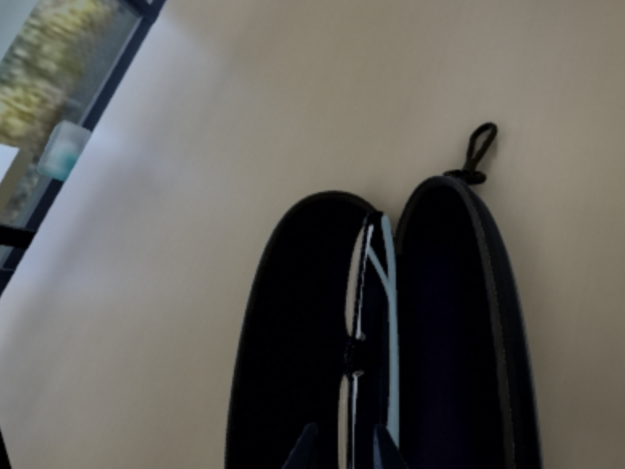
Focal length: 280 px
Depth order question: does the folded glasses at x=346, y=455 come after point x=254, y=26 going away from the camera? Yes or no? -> No.
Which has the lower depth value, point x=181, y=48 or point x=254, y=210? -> Point x=254, y=210.
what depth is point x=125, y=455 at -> 24.3 cm.
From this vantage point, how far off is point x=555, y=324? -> 11.1 cm.
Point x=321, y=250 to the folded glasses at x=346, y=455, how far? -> 9.5 cm.
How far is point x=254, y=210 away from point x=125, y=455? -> 20.8 cm.
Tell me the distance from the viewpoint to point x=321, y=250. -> 16.9 cm.
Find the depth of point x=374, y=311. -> 15.5 cm.
